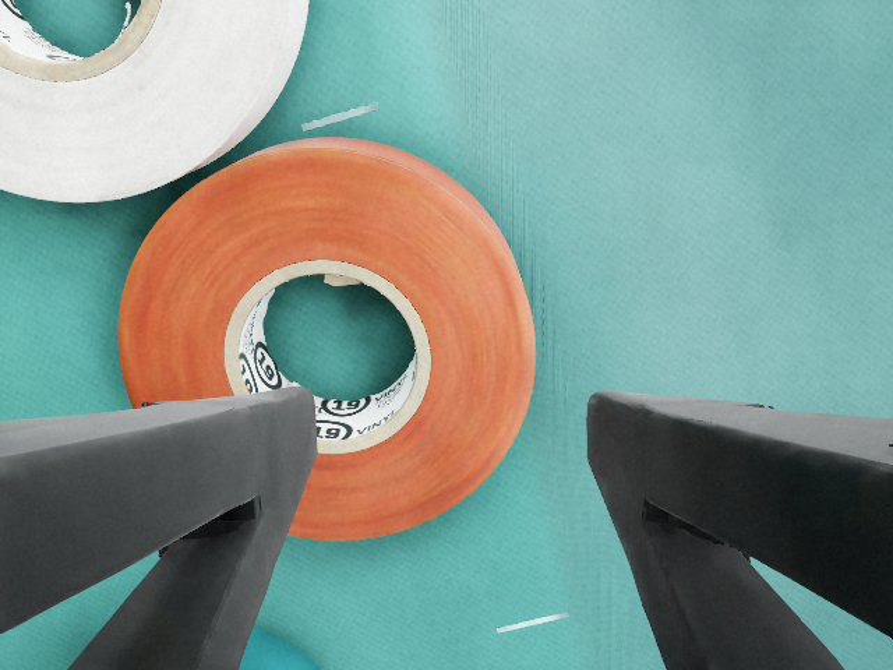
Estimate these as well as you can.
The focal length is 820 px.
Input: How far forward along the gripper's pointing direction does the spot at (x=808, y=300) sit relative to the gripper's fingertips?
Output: ~68 mm
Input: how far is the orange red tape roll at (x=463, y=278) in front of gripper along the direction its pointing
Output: ~30 mm
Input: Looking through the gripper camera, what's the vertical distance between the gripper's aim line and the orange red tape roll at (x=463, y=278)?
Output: 15 mm up
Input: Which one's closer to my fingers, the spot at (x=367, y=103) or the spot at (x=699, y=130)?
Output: the spot at (x=367, y=103)
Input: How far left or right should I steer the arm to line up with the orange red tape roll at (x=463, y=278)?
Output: 2 mm to the right
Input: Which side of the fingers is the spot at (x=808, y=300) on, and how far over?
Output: 80 mm to the right
